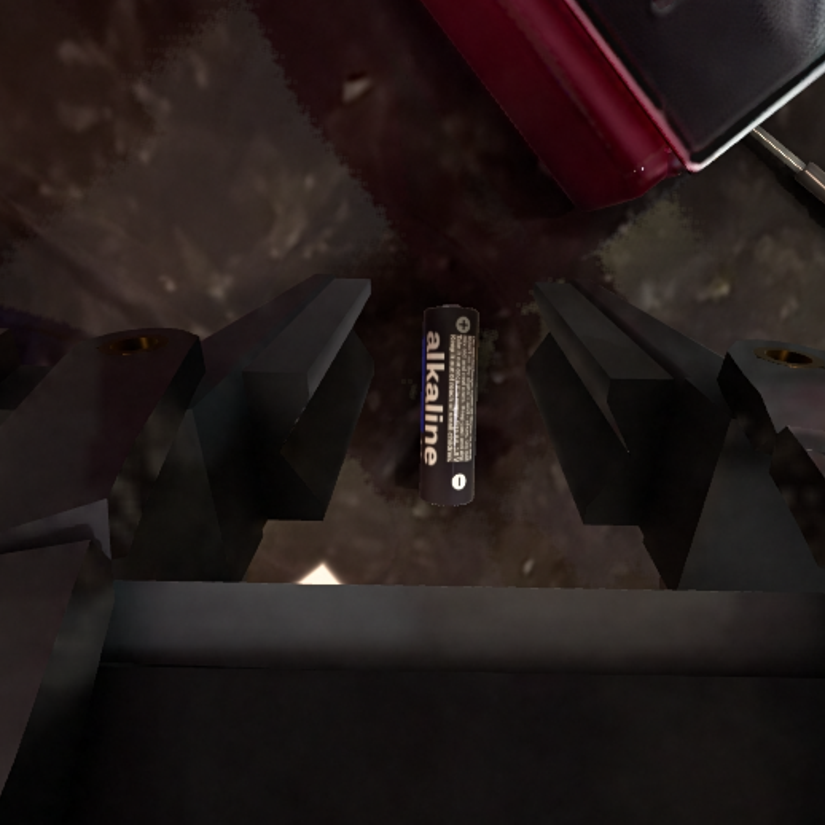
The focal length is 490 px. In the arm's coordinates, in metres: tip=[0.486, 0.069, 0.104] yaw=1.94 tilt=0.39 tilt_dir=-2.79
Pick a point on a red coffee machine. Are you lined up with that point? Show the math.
Red coffee machine: at (542, 34)
Going straight down, the gripper lands at: (450, 332)
Offset right in the picture ~ 0.016 m
Offset up in the picture ~ 0.055 m
Picture right, in the arm's axes = (cos(yaw), sin(yaw)) = (cos(1.94), sin(1.94)) = (-0.361, 0.933)
Picture up, in the arm's axes = (-sin(yaw), cos(yaw)) = (-0.933, -0.361)
Move = offset right * picture right + offset up * picture up = 0.016 * (-0.361, 0.933) + 0.055 * (-0.933, -0.361) = (-0.057, -0.005) m
Goal = tip + move = (0.486, 0.069) + (-0.057, -0.005) = (0.429, 0.064) m
Length of the move = sqrt((-0.057)**2 + (-0.005)**2) = 0.057 m
Lined up (within 0.02 m)? 0.057 >= 0.02, so no
